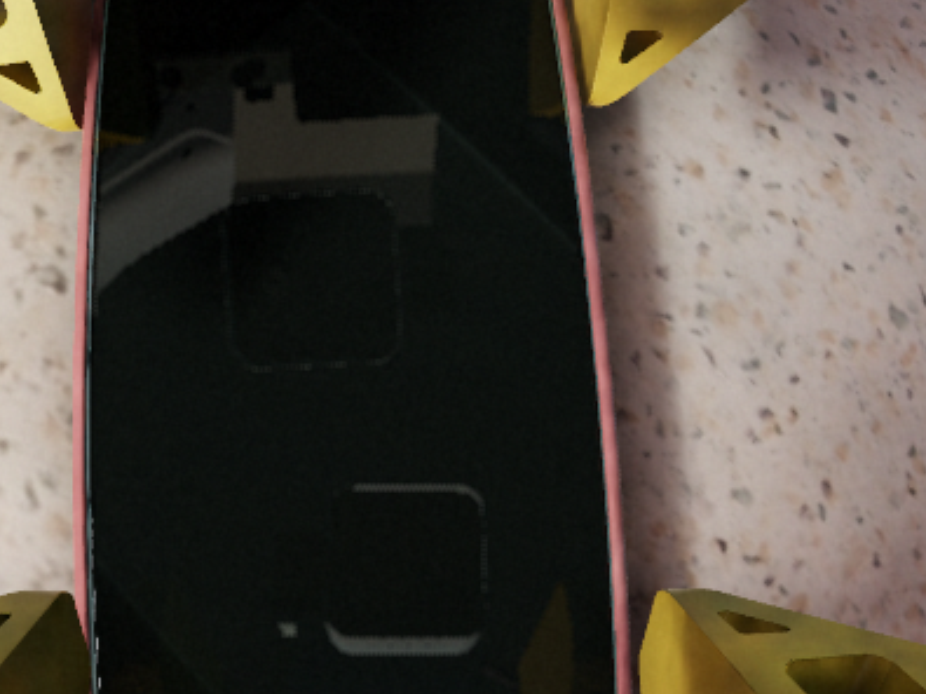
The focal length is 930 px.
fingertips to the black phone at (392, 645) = 2.2cm
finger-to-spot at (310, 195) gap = 6.2cm
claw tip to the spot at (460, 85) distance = 8.0cm
